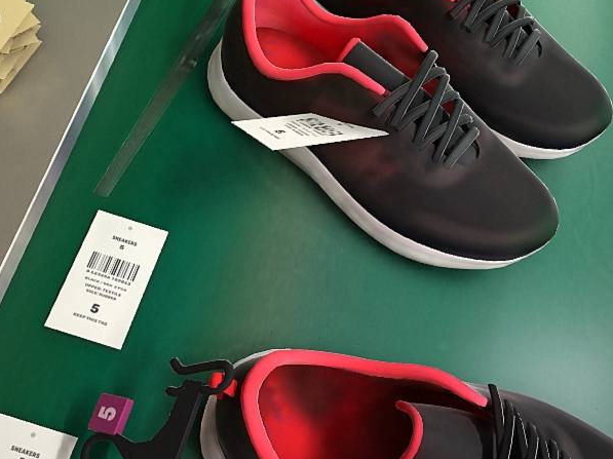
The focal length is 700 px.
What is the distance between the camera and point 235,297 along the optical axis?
42.8 cm

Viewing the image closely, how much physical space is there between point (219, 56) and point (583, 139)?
0.251 m

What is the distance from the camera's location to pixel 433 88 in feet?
1.501

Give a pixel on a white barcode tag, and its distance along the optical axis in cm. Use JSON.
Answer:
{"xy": [4, 458], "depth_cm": 36.4}

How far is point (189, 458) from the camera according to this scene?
1.255 feet

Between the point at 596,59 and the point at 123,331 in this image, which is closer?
the point at 123,331

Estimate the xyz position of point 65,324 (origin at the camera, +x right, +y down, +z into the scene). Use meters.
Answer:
(-0.140, 0.055, 0.400)

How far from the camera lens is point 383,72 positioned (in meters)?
0.420

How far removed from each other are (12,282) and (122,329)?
0.072m

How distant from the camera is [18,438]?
369 mm

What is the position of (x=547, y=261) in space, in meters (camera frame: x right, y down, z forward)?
(0.164, 0.022, 0.475)

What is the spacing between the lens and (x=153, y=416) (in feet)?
1.276

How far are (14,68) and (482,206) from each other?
12.03 inches

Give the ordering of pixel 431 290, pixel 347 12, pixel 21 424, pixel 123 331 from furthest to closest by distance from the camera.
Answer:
pixel 347 12
pixel 431 290
pixel 123 331
pixel 21 424

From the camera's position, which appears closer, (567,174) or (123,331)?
(123,331)

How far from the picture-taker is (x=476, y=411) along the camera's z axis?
0.403 m

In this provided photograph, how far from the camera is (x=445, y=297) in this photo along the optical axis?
451 mm

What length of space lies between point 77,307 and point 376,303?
0.598ft
